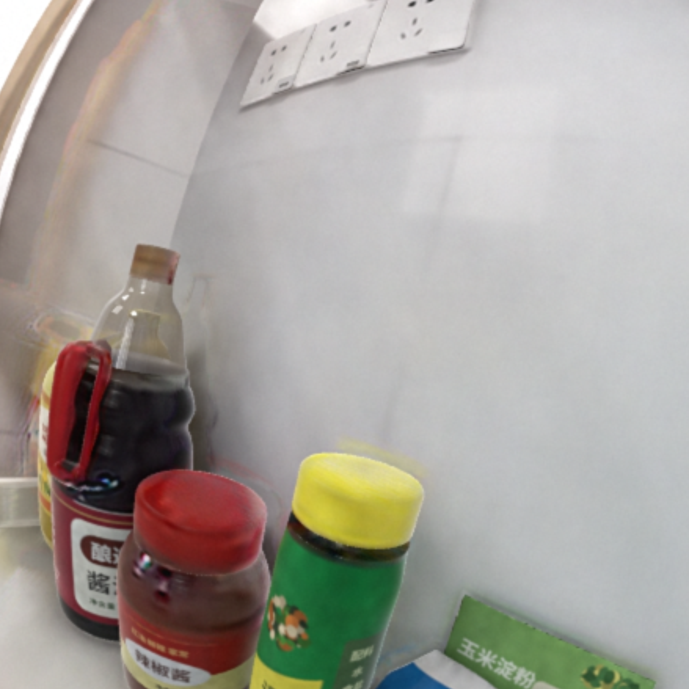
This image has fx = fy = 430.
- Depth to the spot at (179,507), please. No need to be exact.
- about 0.21 m
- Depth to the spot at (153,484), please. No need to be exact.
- about 0.23 m
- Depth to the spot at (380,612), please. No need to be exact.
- about 0.15 m
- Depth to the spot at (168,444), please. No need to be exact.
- about 0.27 m
